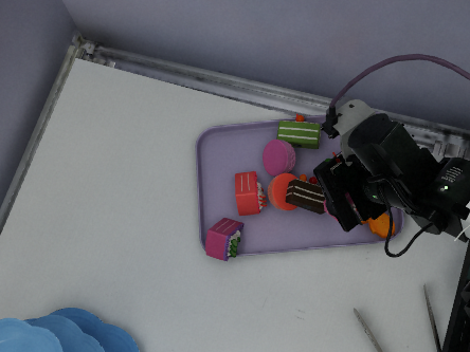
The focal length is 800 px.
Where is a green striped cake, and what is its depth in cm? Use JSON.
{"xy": [308, 135], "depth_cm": 124.6}
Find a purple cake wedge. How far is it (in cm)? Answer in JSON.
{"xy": [223, 229], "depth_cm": 119.3}
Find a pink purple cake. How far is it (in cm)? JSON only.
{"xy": [275, 162], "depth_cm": 123.4}
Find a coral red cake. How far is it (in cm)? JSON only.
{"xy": [243, 186], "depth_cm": 122.4}
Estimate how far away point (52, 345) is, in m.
0.990
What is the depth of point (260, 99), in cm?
135.6
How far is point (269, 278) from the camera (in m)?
1.213
